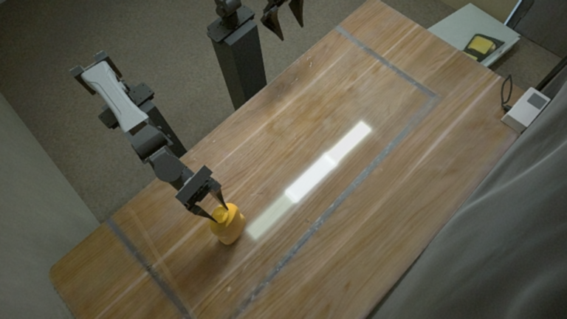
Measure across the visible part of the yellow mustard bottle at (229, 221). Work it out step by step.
True span ~ 8.9 cm
Endpoints: (216, 236), (239, 212)
Span in the image = sqrt((239 - 216)**2 + (236 - 212)**2) = 33 px
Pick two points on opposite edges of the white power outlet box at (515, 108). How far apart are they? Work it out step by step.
True span ~ 13.9 cm
Endpoints: (505, 123), (528, 89)
Span in the image = sqrt((528 - 505)**2 + (123 - 89)**2) = 41 px
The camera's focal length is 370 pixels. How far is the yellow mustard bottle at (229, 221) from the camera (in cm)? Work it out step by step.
Distance = focal length * true span / span in the image = 370 * 8.9 / 33 = 99.8 cm
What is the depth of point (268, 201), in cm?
112.3
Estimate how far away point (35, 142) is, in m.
2.201
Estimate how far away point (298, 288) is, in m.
1.015
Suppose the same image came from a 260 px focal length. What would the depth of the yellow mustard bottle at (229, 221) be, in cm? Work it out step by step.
Distance = focal length * true span / span in the image = 260 * 8.9 / 33 = 70.1 cm
